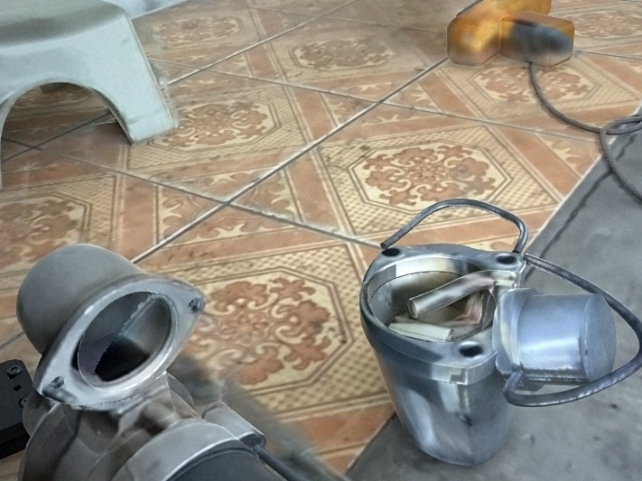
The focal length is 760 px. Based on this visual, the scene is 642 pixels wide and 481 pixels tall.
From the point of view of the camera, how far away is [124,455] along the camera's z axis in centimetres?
36.2

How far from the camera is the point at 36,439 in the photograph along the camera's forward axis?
37.9 cm

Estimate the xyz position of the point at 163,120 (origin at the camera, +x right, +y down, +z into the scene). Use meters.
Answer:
(-0.190, -0.145, 0.946)

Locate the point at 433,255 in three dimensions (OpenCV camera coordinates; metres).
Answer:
(0.074, 0.010, 0.495)

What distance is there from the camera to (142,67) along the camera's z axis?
0.915m

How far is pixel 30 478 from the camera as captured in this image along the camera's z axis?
0.377 metres

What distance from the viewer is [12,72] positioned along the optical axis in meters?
0.830

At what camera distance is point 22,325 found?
1.142ft

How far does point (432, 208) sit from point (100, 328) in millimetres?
264

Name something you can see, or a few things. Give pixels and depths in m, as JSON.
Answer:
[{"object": "grey stool", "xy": [24, 31], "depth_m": 0.833}, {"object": "grey housing", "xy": [451, 388], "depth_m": 0.410}, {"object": "grey cable", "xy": [619, 122], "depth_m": 0.872}]

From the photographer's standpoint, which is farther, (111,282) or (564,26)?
(564,26)

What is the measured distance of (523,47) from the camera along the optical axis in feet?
3.505

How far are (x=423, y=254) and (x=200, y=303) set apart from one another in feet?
0.613

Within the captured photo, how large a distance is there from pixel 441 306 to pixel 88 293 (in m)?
0.213

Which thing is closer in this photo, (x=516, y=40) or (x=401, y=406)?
(x=401, y=406)

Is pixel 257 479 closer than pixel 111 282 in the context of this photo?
No

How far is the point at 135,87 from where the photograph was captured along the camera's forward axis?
0.915 meters

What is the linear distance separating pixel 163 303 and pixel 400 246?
199 mm
